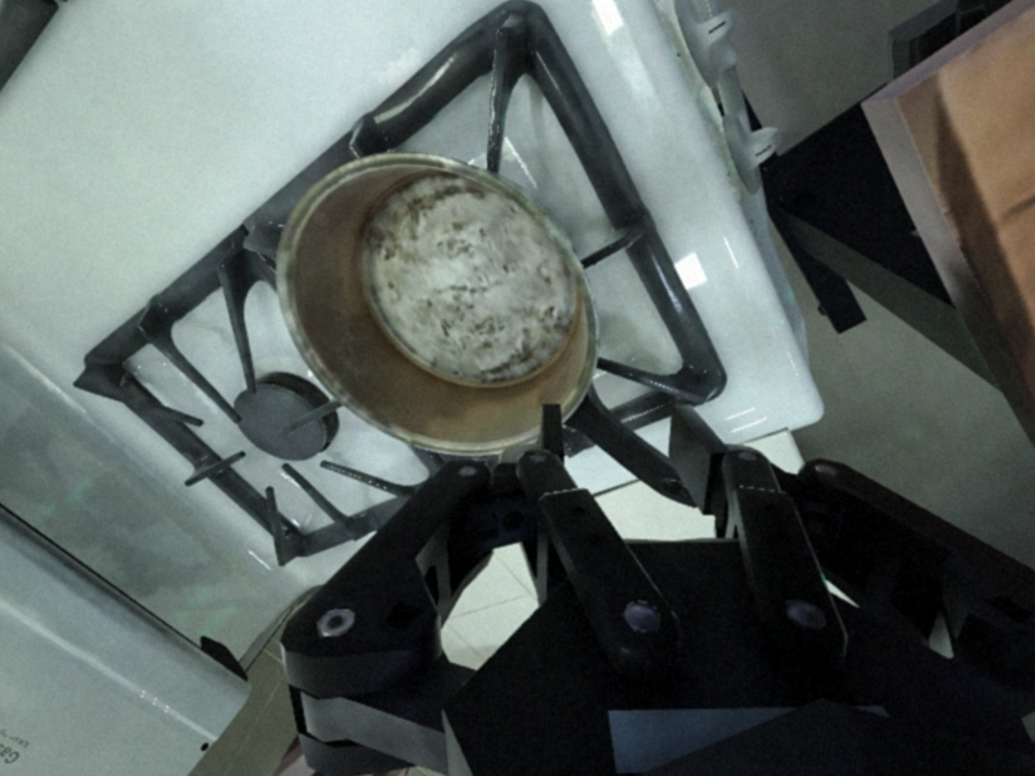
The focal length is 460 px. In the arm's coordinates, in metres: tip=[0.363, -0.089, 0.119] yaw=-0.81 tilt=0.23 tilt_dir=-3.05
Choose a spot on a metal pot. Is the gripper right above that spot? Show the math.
Metal pot: pixel (379, 255)
Going straight down, the gripper lands at: (614, 287)
Gap right in the image ~ -0.141 m
Gap up in the image ~ 0.026 m
Image right, in the arm's axes = (cos(yaw), sin(yaw)) = (cos(-0.81), sin(-0.81)) = (0.689, -0.724)
Image up, in the arm's axes = (-sin(yaw), cos(yaw)) = (0.724, 0.689)
Move = gap right * image right + gap up * image up = -0.141 * (0.689, -0.724) + 0.026 * (0.724, 0.689) = (-0.078, 0.120) m
Target = tip + move = (0.363, -0.089) + (-0.078, 0.120) = (0.285, 0.031) m
Length of the move = sqrt((-0.078)**2 + 0.120**2) = 0.143 m
Lined up (within 0.02 m)? 0.143 >= 0.02, so no
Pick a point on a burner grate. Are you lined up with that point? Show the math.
Burner grate: pixel (173, 306)
Going straight down, the gripper lands at: (614, 287)
Gap right in the image ~ -0.325 m
Gap up in the image ~ -0.033 m
Image right, in the arm's axes = (cos(yaw), sin(yaw)) = (cos(-0.81), sin(-0.81)) = (0.689, -0.724)
Image up, in the arm's axes = (-sin(yaw), cos(yaw)) = (0.724, 0.689)
Move = gap right * image right + gap up * image up = -0.325 * (0.689, -0.724) + (-0.033) * (0.724, 0.689) = (-0.248, 0.213) m
Target = tip + move = (0.363, -0.089) + (-0.248, 0.213) = (0.115, 0.124) m
Length of the move = sqrt((-0.248)**2 + 0.213**2) = 0.327 m
Lined up (within 0.02 m)? 0.327 >= 0.02, so no
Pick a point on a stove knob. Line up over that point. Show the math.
Stove knob: pixel (739, 139)
Going straight down, the gripper lands at: (614, 287)
Gap right in the image ~ 0.068 m
Gap up in the image ~ 0.092 m
Image right, in the arm's axes = (cos(yaw), sin(yaw)) = (cos(-0.81), sin(-0.81)) = (0.689, -0.724)
Image up, in the arm's axes = (-sin(yaw), cos(yaw)) = (0.724, 0.689)
Move = gap right * image right + gap up * image up = 0.068 * (0.689, -0.724) + 0.092 * (0.724, 0.689) = (0.113, 0.014) m
Target = tip + move = (0.363, -0.089) + (0.113, 0.014) = (0.476, -0.075) m
Length of the move = sqrt(0.113**2 + 0.014**2) = 0.114 m
Already lined up (within 0.02 m)? 0.114 >= 0.02, so no
